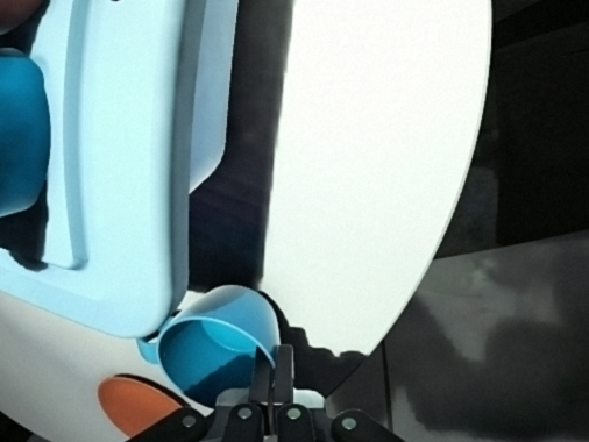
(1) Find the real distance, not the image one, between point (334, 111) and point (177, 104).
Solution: 98 mm
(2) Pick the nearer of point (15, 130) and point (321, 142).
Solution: Point (15, 130)
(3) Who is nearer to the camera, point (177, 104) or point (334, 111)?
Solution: Point (177, 104)
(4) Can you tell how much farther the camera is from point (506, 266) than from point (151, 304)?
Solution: 985 mm
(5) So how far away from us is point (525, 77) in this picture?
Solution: 990 mm
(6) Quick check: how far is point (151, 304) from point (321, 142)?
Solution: 108 mm
